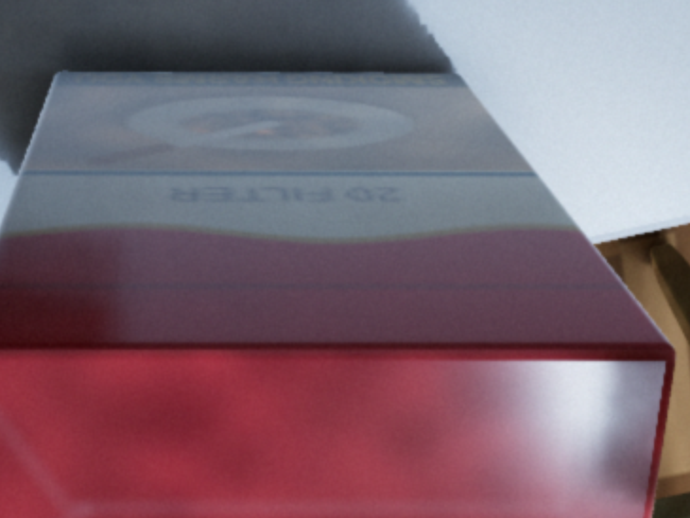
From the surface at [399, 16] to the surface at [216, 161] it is 1.9 in.
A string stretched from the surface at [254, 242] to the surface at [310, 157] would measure 1.1 in.
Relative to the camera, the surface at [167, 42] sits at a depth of 7.1 in.
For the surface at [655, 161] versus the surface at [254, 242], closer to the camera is the surface at [254, 242].
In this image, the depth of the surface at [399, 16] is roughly 7.2 in.
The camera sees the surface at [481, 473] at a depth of 4.2 in.
